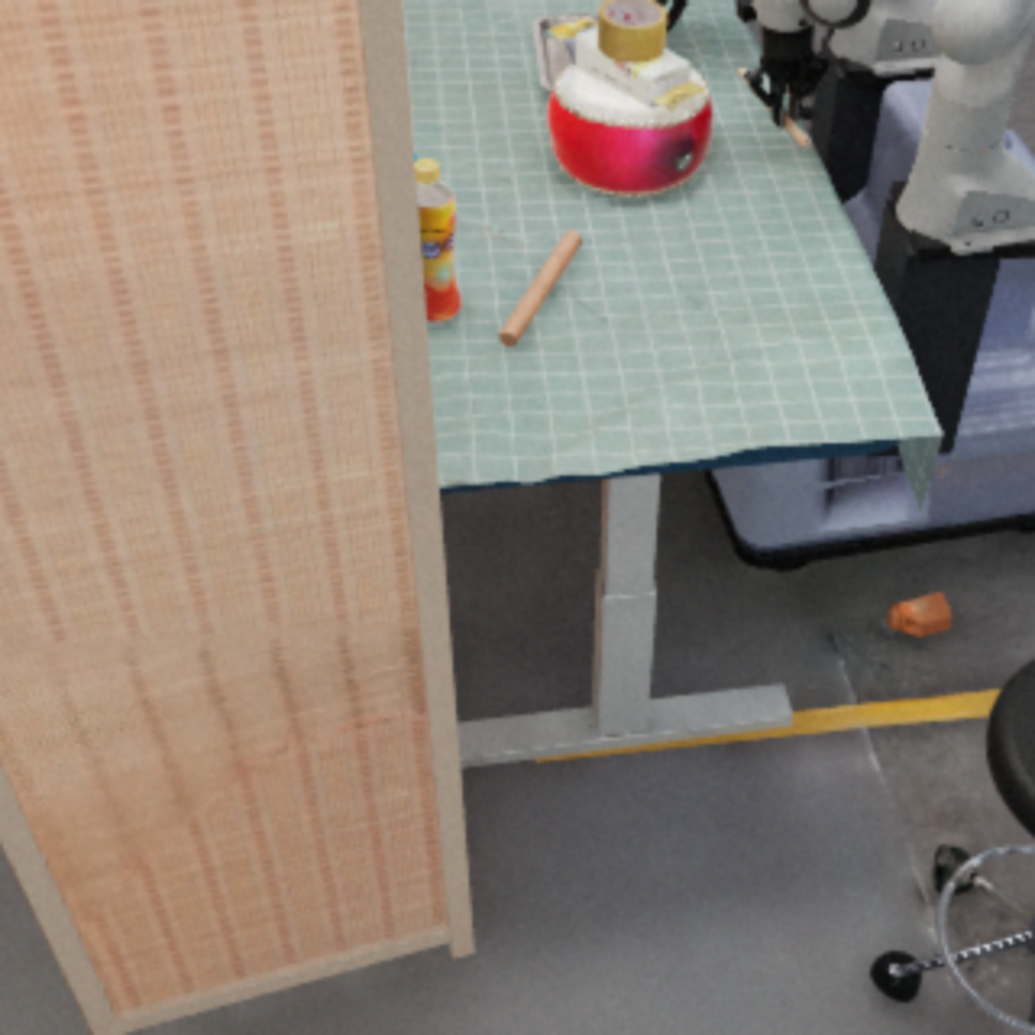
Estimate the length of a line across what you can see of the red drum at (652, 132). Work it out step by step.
Actual size ≈ 23.0 cm
Opposite edges: (550, 129), (710, 134)
Apparent size = √((710 − 550)² + (134 − 129)²) = 160 px
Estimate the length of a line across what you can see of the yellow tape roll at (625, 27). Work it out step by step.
Actual size ≈ 9.2 cm
Opposite edges: (599, 32), (665, 32)
Apparent size = 665 − 599 = 66 px
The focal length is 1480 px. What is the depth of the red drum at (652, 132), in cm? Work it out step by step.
Depth = focal length × actual size / apparent size = 1480 × 23.0 / 160 = 212.8 cm
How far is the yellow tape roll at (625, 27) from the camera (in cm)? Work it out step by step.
Depth = focal length × actual size / apparent size = 1480 × 9.2 / 66 = 206.3 cm
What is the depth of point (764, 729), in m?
2.403
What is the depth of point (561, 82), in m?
2.125
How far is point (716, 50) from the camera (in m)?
2.458
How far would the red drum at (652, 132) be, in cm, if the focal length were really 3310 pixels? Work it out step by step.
Depth = focal length × actual size / apparent size = 3310 × 23.0 / 160 = 475.8 cm
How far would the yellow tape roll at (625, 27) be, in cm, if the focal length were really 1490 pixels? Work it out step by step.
Depth = focal length × actual size / apparent size = 1490 × 9.2 / 66 = 207.7 cm
